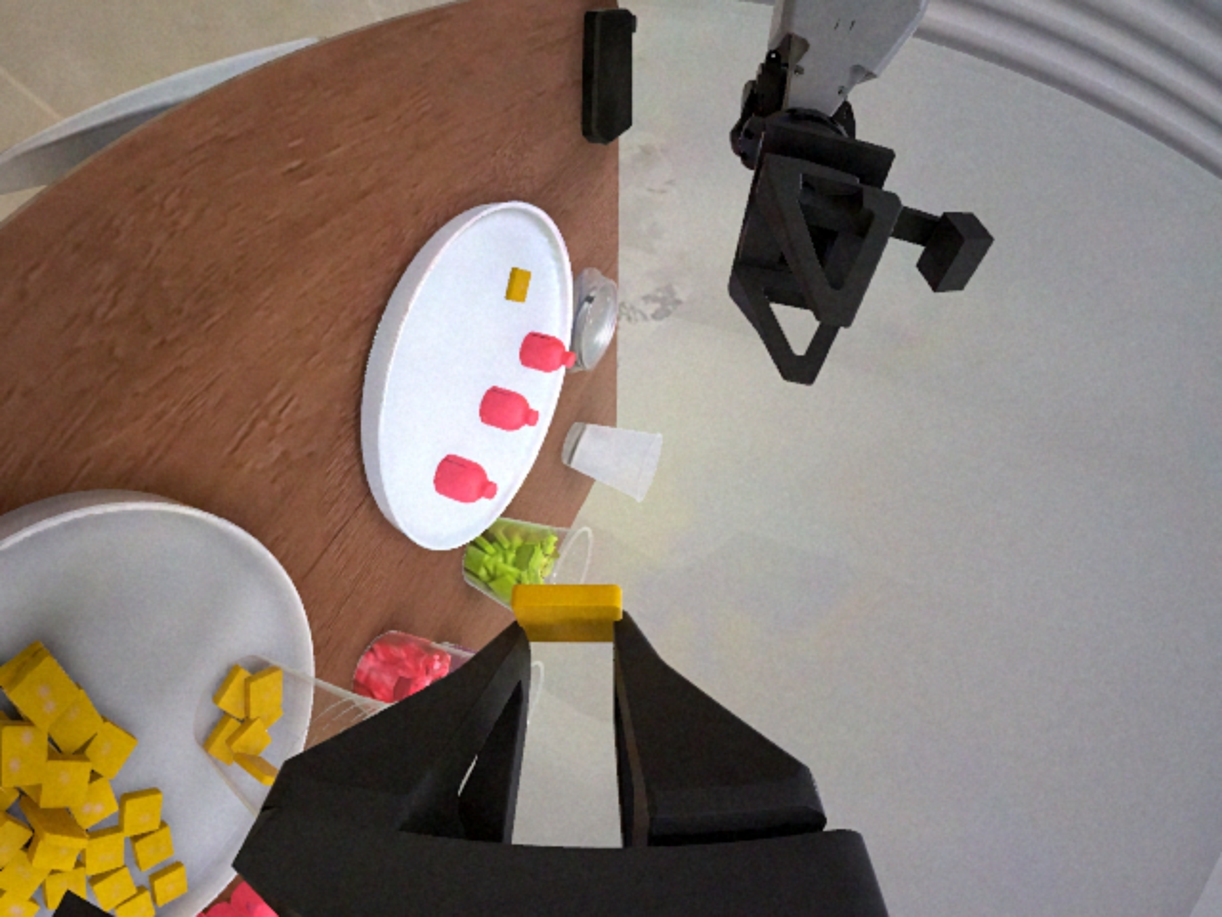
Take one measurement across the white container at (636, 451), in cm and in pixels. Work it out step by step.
Real size ≈ 6.0 cm
Opposite edges: (603, 483), (617, 428)
Apparent size = √((617 − 603)² + (483 − 428)²) = 57 px
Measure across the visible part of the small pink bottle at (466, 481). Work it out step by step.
Real size ≈ 4.1 cm
Opposite edges: (435, 471), (496, 491)
Apparent size = √((496 − 435)² + (491 − 471)²) = 64 px
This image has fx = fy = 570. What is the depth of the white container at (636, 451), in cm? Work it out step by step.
Depth = focal length × real size ÷ apparent size = 570 × 6.0 ÷ 57 = 60.0 cm
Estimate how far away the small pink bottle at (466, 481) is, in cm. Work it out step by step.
Depth = focal length × real size ÷ apparent size = 570 × 4.1 ÷ 64 = 36.5 cm
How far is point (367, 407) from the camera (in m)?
0.27
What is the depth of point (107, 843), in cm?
13.4
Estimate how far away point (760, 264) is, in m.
0.28
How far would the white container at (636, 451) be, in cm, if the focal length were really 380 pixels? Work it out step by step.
Depth = focal length × real size ÷ apparent size = 380 × 6.0 ÷ 57 = 40.0 cm
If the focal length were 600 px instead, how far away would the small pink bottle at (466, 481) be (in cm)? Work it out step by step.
Depth = focal length × real size ÷ apparent size = 600 × 4.1 ÷ 64 = 38.4 cm
